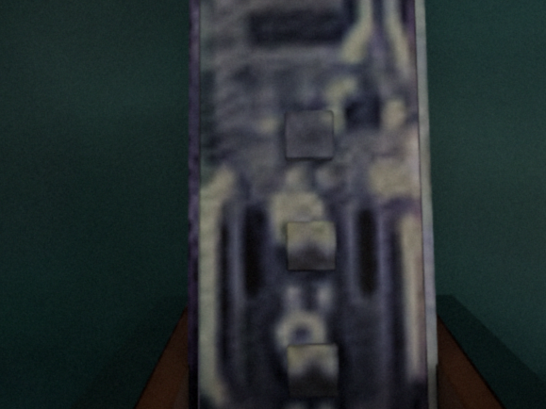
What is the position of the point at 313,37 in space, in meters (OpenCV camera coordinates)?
(0.004, -0.018, 0.064)

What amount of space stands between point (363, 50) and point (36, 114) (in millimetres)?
87

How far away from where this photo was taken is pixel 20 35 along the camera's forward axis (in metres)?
0.127

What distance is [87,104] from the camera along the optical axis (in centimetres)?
12.7

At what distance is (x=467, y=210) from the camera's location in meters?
0.125

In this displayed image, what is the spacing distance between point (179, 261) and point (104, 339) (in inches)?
0.90

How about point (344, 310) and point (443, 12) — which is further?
point (443, 12)

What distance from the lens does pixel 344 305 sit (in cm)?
6.1

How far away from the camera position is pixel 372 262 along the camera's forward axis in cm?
6.1

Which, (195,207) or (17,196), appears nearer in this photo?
(195,207)

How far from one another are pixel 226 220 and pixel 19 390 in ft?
0.295

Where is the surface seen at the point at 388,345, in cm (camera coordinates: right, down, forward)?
(1.1, 1.4, 6.0)

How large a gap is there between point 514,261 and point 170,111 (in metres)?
0.077

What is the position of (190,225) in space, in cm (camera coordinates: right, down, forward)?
(-0.9, 0.2, 6.3)

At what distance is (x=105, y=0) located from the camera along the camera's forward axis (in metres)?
0.126

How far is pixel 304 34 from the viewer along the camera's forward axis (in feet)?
0.209

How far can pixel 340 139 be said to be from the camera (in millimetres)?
62

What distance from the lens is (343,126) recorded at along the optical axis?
63 mm

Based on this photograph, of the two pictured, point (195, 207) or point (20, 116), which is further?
point (20, 116)

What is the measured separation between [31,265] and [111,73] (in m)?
0.043
